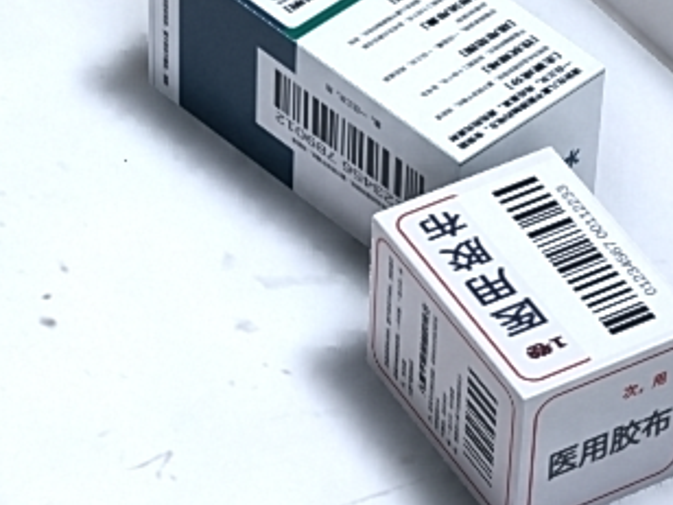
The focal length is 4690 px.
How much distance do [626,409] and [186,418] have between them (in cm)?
7.5

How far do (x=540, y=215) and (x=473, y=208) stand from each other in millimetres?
11

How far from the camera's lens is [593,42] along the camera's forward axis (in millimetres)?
838

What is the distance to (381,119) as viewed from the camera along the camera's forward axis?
776 mm

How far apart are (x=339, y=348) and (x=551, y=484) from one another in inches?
2.10

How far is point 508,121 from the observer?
0.772 metres

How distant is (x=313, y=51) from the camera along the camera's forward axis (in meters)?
0.783

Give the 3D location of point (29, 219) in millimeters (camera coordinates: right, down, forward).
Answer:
(-53, -6, 803)

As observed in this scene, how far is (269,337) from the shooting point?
0.784 m

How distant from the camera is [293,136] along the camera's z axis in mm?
799

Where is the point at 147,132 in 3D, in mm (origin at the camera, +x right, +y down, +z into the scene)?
(-33, -21, 819)

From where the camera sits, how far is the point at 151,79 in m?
0.826

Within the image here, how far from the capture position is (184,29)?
80.9cm
